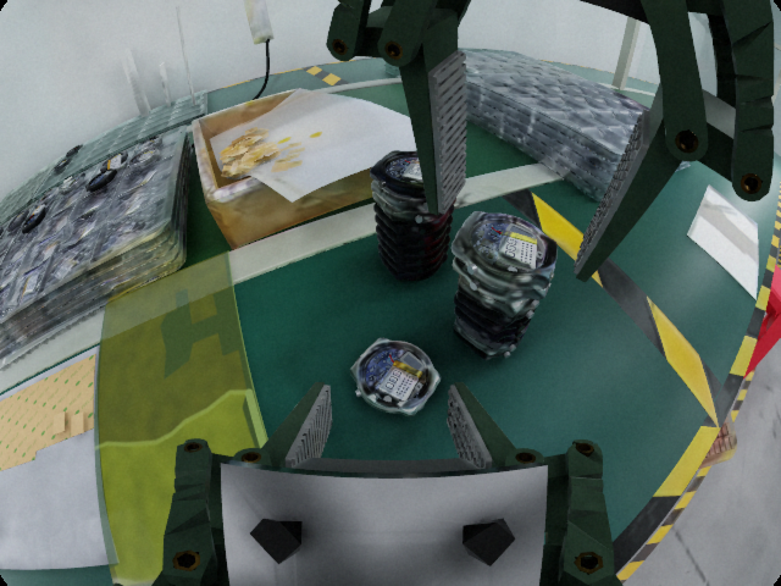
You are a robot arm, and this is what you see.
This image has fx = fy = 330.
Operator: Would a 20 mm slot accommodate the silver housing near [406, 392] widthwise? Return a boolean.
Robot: False
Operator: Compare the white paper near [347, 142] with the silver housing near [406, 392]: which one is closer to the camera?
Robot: silver housing
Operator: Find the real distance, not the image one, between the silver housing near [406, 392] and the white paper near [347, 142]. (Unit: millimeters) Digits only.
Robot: 218
